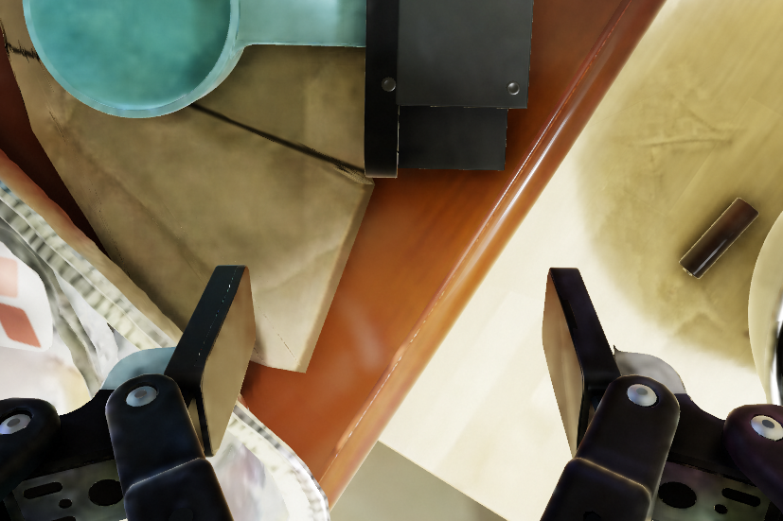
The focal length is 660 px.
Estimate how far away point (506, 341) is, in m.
0.407
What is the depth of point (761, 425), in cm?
10.3
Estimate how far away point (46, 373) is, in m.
0.263
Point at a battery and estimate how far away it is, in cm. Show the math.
Position in the image: (741, 214)
Endpoints: (687, 272), (749, 204)
Apparent size = sqrt((749 - 687)**2 + (272 - 204)**2) = 92 px
Real size ~ 5.0 cm
Distance from the camera = focal length * real size / apparent size = 660 * 5.0 / 92 = 35.9 cm
